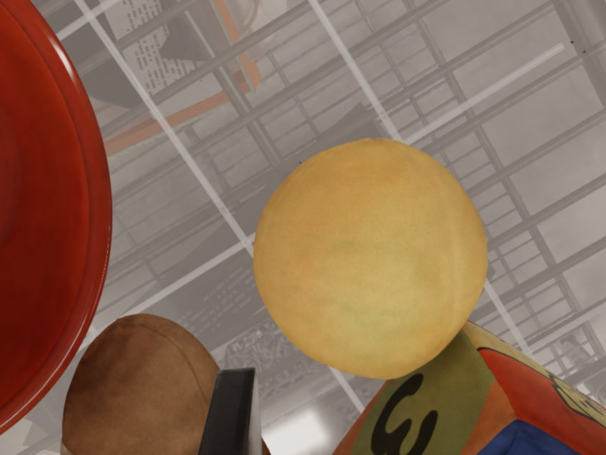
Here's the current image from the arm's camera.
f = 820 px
[request] What's the distance to the yellow toy at [329, 269] from the camera position, in m?
[reply] 0.208 meters.
[request] How far is the yellow toy at [329, 269] to the spot at pixel [418, 398], in m?
[reply] 0.059 meters.
[request] The spot at pixel [418, 398] — depth, in m?
[reply] 0.243 meters.
[request] How far is it from the spot at pixel [310, 343] over to the spot at pixel [325, 317], in m?
[reply] 0.012 meters.
[request] Taking 0.14 meters as the threshold, is the spot at pixel [85, 326] beyond it from the camera? Reply YES or NO.
[reply] YES.
[request] What's the distance from my viewpoint to the spot at pixel [310, 343], in m?
[reply] 0.219 meters.
